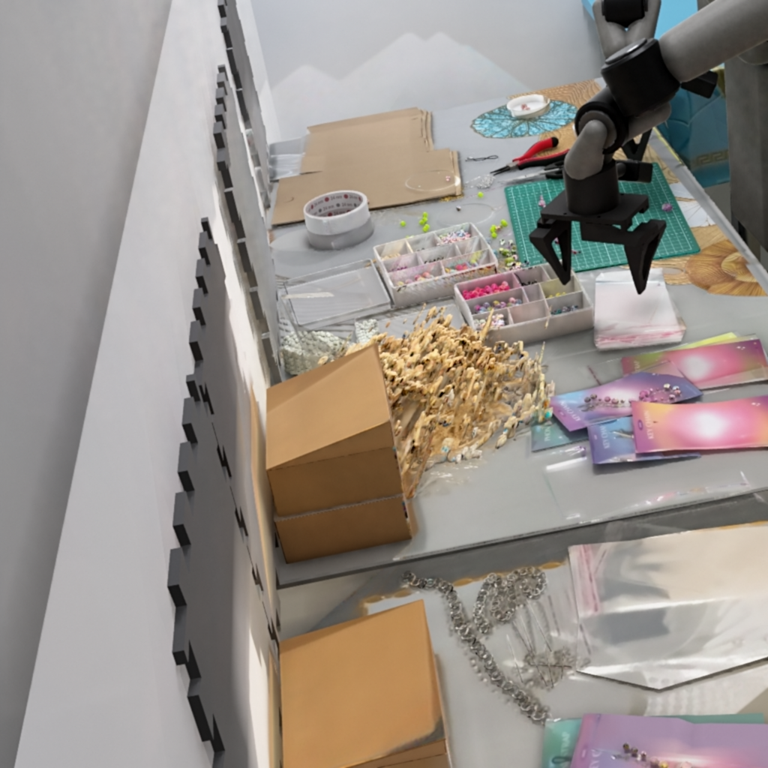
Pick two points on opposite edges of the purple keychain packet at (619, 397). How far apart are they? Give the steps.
Actual size ≈ 15.0 cm
Endpoints: (555, 415), (687, 379)
Size in the image = √((687 - 555)² + (415 - 379)²) = 137 px
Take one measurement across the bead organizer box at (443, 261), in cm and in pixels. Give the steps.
Actual size ≈ 14.4 cm
Endpoints: (383, 277), (491, 250)
Size in the image = √((491 - 383)² + (277 - 250)²) = 111 px
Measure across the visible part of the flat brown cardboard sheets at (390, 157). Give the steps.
Actual size ≈ 23.7 cm
Endpoints: (299, 173), (449, 148)
Size in the image = √((449 - 299)² + (173 - 148)²) = 152 px
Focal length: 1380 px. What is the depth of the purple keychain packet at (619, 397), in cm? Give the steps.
Depth = focal length × actual size / size in the image = 1380 × 15.0 / 137 = 151.1 cm
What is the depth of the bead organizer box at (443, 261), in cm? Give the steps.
Depth = focal length × actual size / size in the image = 1380 × 14.4 / 111 = 179.0 cm
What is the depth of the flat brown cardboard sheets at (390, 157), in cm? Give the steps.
Depth = focal length × actual size / size in the image = 1380 × 23.7 / 152 = 215.2 cm
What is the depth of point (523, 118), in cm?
220.2
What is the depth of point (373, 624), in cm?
111.7
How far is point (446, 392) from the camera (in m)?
1.432
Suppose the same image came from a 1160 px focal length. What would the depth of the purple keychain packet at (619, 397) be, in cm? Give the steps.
Depth = focal length × actual size / size in the image = 1160 × 15.0 / 137 = 127.0 cm
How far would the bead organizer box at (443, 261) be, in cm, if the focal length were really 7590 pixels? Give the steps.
Depth = focal length × actual size / size in the image = 7590 × 14.4 / 111 = 984.6 cm
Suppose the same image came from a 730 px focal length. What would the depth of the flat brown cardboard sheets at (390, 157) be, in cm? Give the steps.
Depth = focal length × actual size / size in the image = 730 × 23.7 / 152 = 113.8 cm
